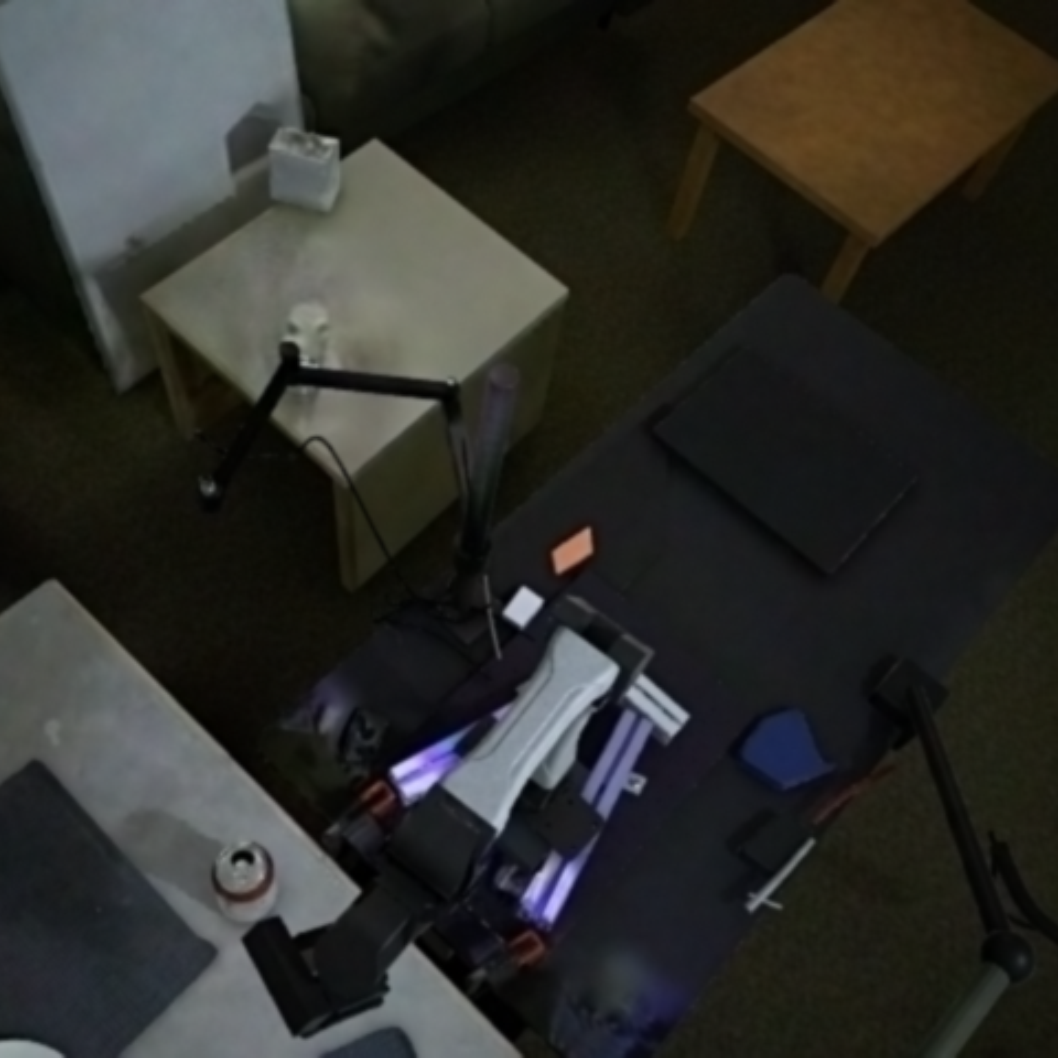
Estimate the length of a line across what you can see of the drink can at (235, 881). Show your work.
Real span ≈ 6.7 cm
Edge pixels: (211, 881), (275, 881)
Span in pixels = 275 - 211 = 64 px
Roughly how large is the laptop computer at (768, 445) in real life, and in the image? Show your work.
Real span ≈ 33.7 cm
Edge pixels: (699, 389), (870, 528)
Span in pixels = sqrt((870 - 699)^2 + (528 - 389)^2) = 220 px
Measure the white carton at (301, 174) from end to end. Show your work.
Real span ≈ 14.7 cm
Edge pixels: (295, 204), (311, 132)
Span in pixels = sqrt((311 - 295)^2 + (204 - 132)^2) = 74 px
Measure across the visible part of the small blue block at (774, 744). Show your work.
Real span ≈ 9.0 cm
Edge pixels: (760, 723), (799, 782)
Span in pixels = sqrt((799 - 760)^2 + (782 - 723)^2) = 71 px
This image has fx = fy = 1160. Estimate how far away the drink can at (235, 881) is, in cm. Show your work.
Depth = focal length * real span / span in pixels = 1160 * 6.7 / 64 = 121.4 cm
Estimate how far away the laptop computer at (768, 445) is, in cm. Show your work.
Depth = focal length * real span / span in pixels = 1160 * 33.7 / 220 = 177.7 cm
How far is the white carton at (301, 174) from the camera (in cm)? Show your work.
Depth = focal length * real span / span in pixels = 1160 * 14.7 / 74 = 230.4 cm
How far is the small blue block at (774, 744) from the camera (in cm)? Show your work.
Depth = focal length * real span / span in pixels = 1160 * 9.0 / 71 = 147.0 cm
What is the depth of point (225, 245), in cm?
220.4
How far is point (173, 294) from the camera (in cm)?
212.9
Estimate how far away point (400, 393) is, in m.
1.521
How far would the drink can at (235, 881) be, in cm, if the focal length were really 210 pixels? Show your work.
Depth = focal length * real span / span in pixels = 210 * 6.7 / 64 = 22.0 cm
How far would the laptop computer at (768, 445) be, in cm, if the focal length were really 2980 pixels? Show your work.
Depth = focal length * real span / span in pixels = 2980 * 33.7 / 220 = 456.5 cm
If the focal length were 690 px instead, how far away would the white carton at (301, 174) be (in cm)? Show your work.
Depth = focal length * real span / span in pixels = 690 * 14.7 / 74 = 137.1 cm
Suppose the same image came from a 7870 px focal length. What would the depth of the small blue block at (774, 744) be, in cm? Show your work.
Depth = focal length * real span / span in pixels = 7870 * 9.0 / 71 = 997.6 cm
